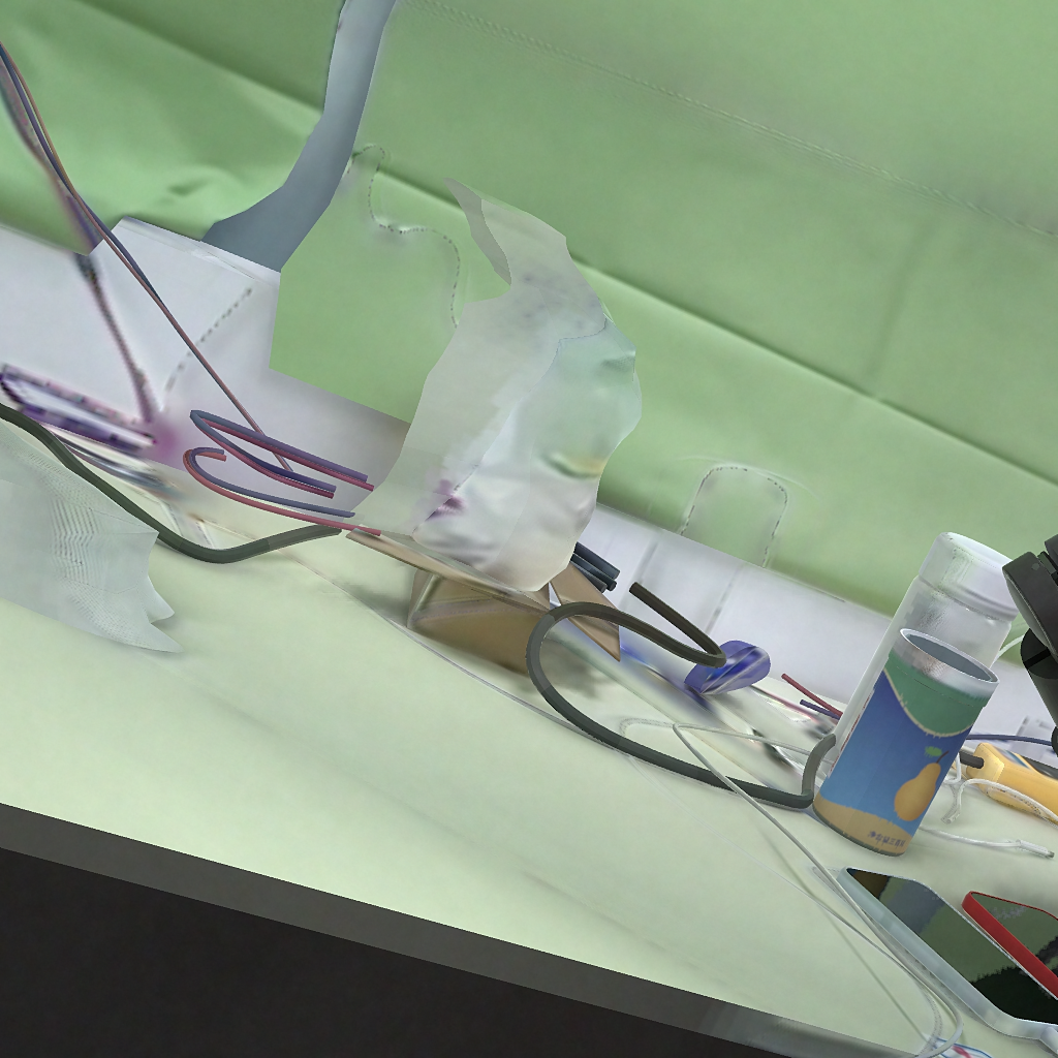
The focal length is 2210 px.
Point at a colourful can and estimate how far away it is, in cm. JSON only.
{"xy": [923, 735], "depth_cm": 128.3}
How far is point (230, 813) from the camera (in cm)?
93.3
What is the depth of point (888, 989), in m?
1.09
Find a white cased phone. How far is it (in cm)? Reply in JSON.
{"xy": [1013, 1008], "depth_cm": 111.9}
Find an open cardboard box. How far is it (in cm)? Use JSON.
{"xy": [472, 629], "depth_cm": 130.7}
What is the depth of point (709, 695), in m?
1.47
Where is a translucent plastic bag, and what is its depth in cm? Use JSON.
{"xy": [111, 588], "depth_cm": 108.4}
